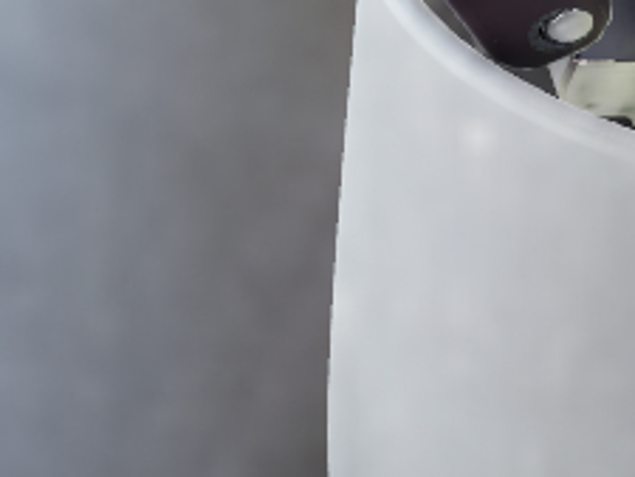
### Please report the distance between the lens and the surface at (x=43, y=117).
14.4 in

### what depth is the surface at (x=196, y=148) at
14.3 in

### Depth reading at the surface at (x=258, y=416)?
11.8 in

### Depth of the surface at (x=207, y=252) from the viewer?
13.2 in

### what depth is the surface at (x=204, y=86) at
15.0 in

